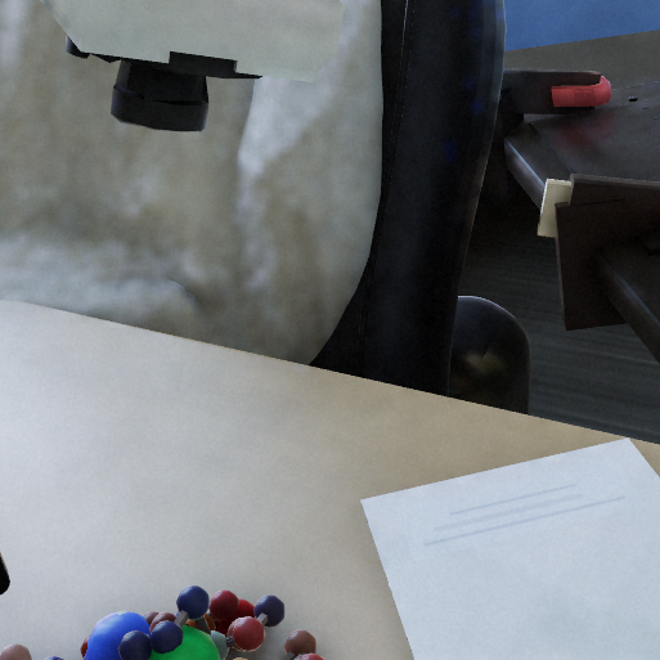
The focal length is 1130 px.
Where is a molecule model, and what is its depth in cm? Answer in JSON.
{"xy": [242, 622], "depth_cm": 29.5}
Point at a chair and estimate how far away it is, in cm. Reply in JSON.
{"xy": [431, 85], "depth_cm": 47.5}
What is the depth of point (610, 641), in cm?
29.1
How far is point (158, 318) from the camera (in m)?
0.545
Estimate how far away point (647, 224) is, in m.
0.562
